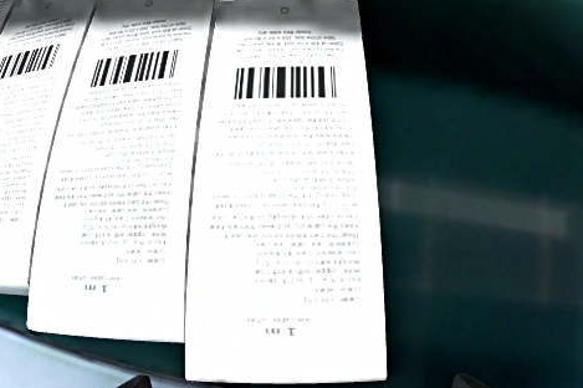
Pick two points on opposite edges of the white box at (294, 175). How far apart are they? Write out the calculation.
Actual size ~ 6.2 cm
Edges: (195, 175), (376, 175)
Size in the image = 376 - 195 = 181 px
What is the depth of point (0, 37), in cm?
15.9
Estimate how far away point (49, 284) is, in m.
0.12
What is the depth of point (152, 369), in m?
0.14
